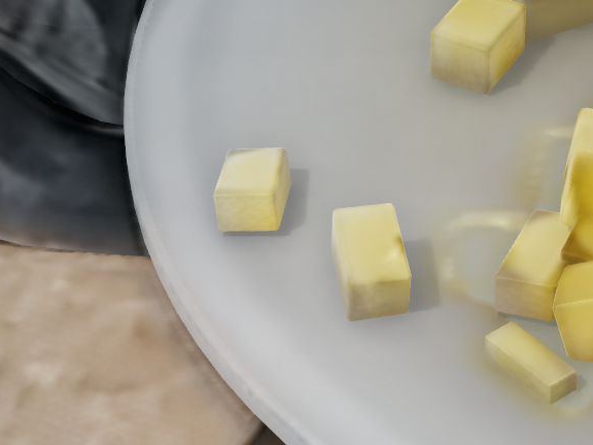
Query: How far from the camera would you say the potato cube at (495, 35) is?
(1) 93 cm
(2) 52 cm
Result: 2
Query: How much distance separates the camera from point (356, 409)?
(1) 46 cm
(2) 27 cm
Result: 1
Query: What's the camera's distance to point (484, 57)?
(1) 140 cm
(2) 86 cm
(3) 52 cm
(4) 230 cm
Result: 3
Query: depth of point (554, 44)
(1) 25 cm
(2) 54 cm
Result: 2
Query: Compute the depth of point (476, 178) in camera coordinates.
(1) 82 cm
(2) 51 cm
Result: 2
